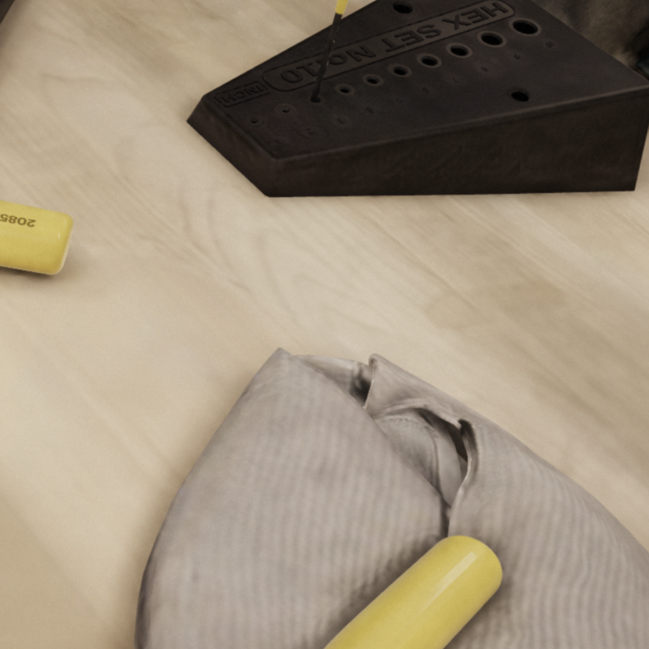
Estimate the distance between the camera and pixel x=133, y=11. In inches, please.
Answer: about 23.1 inches
For this image, determine the depth of the black hex key holder at x=558, y=103. In inches, please.
Answer: about 21.8 inches
Pixel x=553, y=361 — depth? In inches, please.
Answer: about 18.5 inches
Say which is more distant from the camera: pixel x=627, y=391 or pixel x=252, y=453.
Answer: pixel x=627, y=391
distance from camera to pixel x=62, y=349? In inches, please.
Answer: about 15.3 inches
